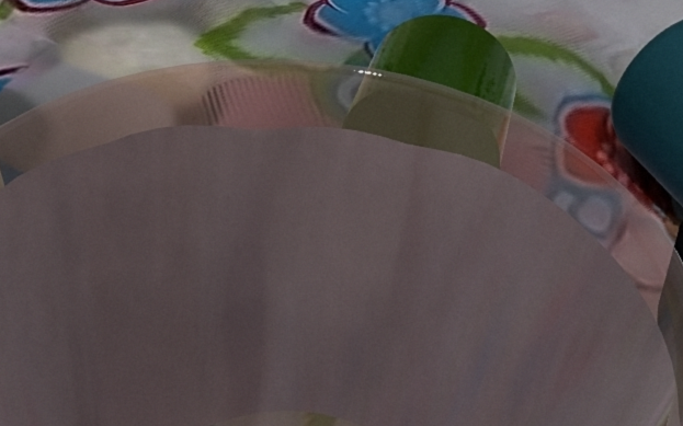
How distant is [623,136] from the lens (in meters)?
0.288

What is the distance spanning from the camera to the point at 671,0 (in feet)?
1.346

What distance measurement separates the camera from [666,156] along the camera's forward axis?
0.872 ft

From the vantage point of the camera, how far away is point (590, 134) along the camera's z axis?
0.319 meters

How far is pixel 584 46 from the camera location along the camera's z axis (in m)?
0.369

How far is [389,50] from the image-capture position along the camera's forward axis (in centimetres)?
26.8

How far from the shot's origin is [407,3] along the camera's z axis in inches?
15.08

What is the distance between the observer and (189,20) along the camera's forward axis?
1.167 feet

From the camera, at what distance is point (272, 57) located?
0.340 m

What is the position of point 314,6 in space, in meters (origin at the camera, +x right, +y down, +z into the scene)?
(-0.012, -0.094, 0.374)
